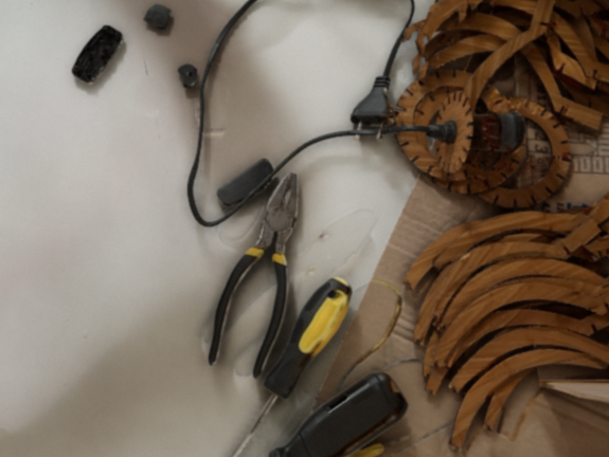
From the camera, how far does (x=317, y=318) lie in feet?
1.478

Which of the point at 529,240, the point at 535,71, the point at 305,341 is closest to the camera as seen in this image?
the point at 305,341

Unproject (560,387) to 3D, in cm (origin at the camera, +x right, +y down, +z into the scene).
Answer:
(18.1, 11.3, 45.2)

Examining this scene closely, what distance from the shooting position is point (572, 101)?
513mm

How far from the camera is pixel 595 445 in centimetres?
47.9

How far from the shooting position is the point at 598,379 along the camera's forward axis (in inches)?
19.03

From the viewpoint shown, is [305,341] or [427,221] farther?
[427,221]

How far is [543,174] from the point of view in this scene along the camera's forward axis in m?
0.508

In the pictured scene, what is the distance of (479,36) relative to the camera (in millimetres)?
513

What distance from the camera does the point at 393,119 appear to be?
490 millimetres

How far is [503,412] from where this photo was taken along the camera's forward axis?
0.477 meters

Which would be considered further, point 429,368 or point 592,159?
point 592,159

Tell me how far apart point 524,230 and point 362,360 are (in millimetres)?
159

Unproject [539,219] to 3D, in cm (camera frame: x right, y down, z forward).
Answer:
(17.8, -0.7, 48.8)

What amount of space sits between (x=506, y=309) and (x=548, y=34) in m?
0.221

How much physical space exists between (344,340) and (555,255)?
0.170m

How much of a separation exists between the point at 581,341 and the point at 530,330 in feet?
0.126

